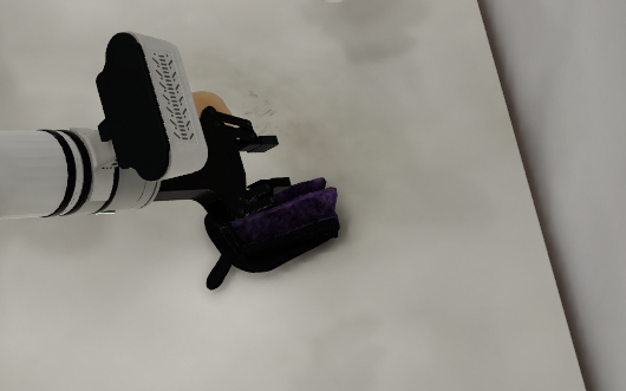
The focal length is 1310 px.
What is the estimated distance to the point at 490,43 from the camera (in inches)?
58.66

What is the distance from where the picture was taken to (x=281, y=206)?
122.3 cm

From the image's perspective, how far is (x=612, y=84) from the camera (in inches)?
42.36

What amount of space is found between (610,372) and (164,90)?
0.517 m

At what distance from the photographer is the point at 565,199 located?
1.235 m

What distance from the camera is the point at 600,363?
1.160 metres

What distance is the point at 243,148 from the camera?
101.7cm

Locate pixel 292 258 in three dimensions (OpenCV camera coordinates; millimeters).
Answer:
(-19, 58, 1215)

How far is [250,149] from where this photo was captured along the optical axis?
102.8 cm

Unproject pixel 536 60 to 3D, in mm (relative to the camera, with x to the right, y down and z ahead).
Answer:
(221, -133, 1301)

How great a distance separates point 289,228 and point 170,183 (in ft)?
0.999

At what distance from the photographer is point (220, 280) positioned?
1.197 m

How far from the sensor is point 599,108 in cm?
111.4

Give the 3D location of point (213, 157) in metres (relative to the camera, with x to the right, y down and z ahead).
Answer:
(-0.074, -0.028, 0.969)
